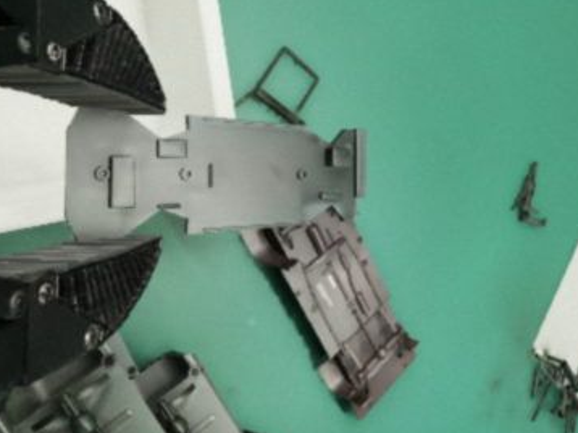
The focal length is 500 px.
depth to the black roll bar at (265, 99) = 34.7 cm
sensor-to-spot at (150, 420) distance = 25.9 cm
straight-line distance the flat grey chassis at (108, 196) to the white card at (575, 333) = 58.4 cm
